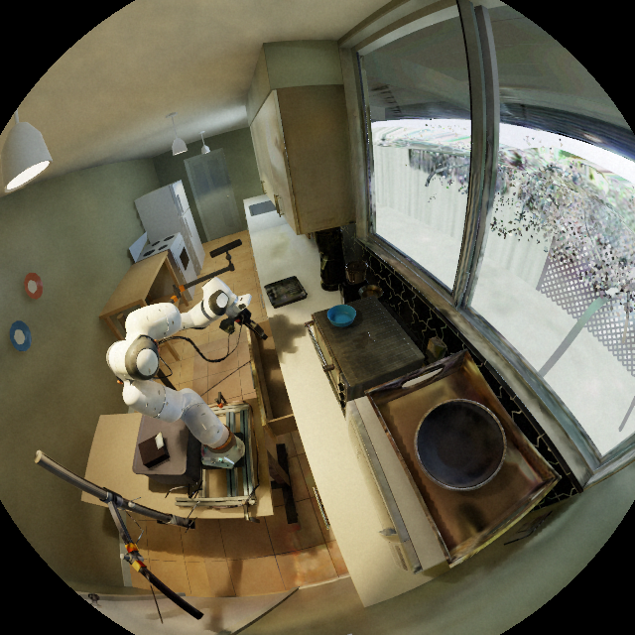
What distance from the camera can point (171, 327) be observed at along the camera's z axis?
666 mm

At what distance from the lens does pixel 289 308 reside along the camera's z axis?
1580 mm

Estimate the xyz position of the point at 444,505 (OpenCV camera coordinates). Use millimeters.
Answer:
(298, 440, 421)

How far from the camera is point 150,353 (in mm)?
537

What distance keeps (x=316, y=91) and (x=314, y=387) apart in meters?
1.436

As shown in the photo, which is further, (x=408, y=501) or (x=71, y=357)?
(x=71, y=357)

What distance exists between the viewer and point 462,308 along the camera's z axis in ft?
2.925

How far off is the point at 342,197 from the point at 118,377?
132.6cm

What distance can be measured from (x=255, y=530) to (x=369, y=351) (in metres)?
1.530

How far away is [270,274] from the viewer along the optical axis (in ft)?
6.385

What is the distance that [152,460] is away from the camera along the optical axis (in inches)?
29.98

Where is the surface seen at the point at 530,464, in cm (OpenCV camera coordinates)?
(56.3, 39.0, 41.5)

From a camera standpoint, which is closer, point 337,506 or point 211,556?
point 337,506

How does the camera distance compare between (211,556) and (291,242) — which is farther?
(291,242)

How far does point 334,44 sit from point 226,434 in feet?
6.166

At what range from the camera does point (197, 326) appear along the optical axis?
2.991 ft

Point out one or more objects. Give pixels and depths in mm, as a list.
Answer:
- dark round dish [451,441]: 535 mm
- black baking tray [282,289]: 1752 mm
- blue bowl [337,316]: 1065 mm

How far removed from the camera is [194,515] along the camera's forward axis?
77.8 cm
